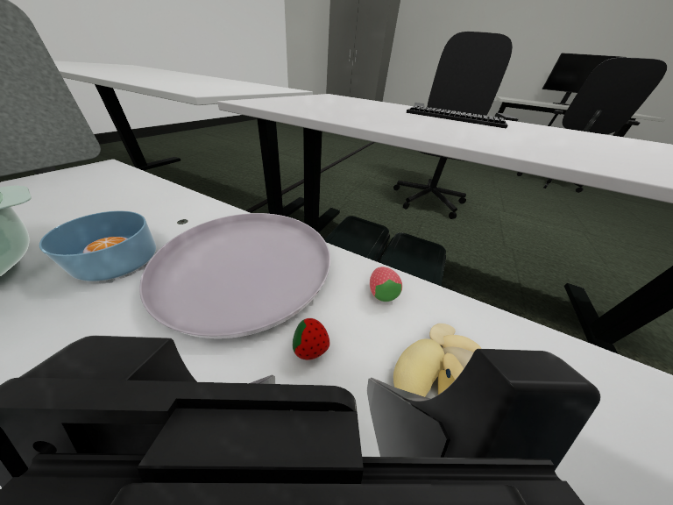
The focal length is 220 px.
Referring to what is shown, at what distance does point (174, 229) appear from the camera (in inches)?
16.81

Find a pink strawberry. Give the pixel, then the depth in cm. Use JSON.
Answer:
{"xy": [380, 280], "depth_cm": 30.8}

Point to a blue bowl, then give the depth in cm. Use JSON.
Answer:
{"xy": [78, 232], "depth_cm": 34.1}

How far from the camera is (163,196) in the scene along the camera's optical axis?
51.8 centimetres

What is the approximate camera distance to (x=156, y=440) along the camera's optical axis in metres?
0.03

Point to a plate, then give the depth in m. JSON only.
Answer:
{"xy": [213, 280], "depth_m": 0.332}

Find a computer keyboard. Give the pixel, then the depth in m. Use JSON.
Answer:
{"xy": [471, 118], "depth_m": 0.817}

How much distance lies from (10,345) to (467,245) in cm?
176.8

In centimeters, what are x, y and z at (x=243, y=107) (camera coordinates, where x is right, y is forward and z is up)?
(-29.0, 69.1, 45.1)

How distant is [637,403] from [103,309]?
648 millimetres

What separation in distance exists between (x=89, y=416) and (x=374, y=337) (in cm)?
28.1

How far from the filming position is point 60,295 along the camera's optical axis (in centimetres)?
29.6

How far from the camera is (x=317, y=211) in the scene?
1359mm

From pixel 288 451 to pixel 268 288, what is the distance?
1.029ft

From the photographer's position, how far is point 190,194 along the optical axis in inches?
21.20

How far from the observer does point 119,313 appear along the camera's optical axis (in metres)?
0.28

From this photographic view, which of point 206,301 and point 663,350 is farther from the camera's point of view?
point 663,350

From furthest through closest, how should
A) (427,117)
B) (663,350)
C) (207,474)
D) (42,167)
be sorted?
(663,350) > (427,117) > (42,167) > (207,474)

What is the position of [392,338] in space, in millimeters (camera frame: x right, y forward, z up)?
(72, 287, -112)

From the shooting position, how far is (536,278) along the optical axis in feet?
4.25

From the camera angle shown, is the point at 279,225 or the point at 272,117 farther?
the point at 272,117

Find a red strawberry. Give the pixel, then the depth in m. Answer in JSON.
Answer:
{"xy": [310, 329], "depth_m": 0.241}
